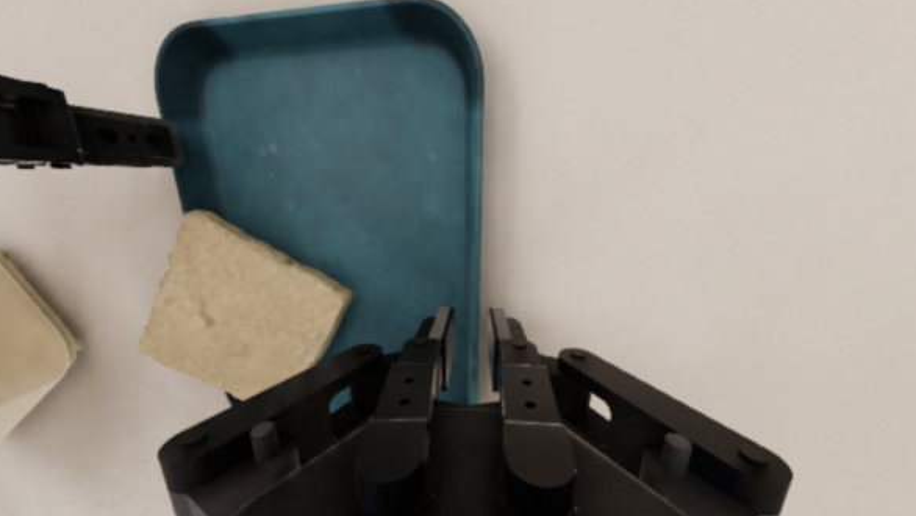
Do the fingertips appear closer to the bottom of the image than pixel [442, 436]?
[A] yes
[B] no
B
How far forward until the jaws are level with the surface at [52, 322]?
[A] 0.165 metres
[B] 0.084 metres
B
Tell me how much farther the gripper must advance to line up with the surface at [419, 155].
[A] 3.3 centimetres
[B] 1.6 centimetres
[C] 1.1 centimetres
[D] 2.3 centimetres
A
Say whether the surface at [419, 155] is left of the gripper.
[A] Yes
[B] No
A
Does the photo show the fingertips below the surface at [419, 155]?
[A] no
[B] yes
B
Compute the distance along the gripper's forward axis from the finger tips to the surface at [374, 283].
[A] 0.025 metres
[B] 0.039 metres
B
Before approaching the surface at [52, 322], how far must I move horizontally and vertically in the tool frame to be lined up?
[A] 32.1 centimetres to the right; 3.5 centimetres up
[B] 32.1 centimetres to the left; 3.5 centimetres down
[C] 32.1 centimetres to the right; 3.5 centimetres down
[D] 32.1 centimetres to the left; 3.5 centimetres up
B
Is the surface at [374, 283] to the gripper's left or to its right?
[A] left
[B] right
A
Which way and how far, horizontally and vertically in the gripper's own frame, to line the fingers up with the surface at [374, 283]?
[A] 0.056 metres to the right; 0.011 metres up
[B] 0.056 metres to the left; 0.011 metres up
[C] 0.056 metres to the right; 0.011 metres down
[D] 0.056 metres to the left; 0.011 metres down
B
